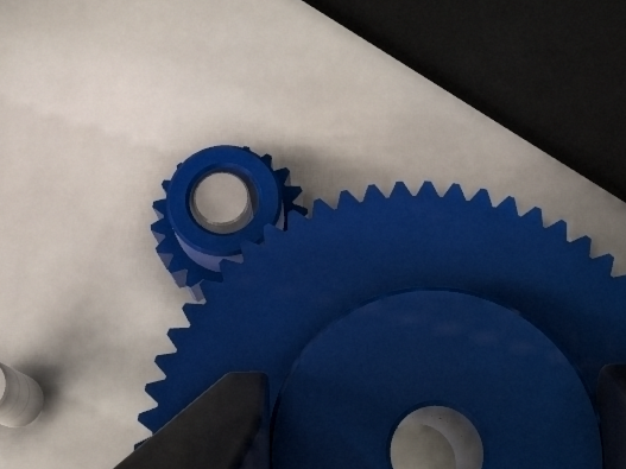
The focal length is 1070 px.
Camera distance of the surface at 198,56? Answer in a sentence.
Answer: Its depth is about 170 mm.
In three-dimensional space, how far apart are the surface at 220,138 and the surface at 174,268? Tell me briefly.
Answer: Best guess: 26 mm.
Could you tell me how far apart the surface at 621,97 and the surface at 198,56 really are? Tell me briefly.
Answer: 70 mm
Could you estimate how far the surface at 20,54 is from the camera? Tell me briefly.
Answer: 170 mm.
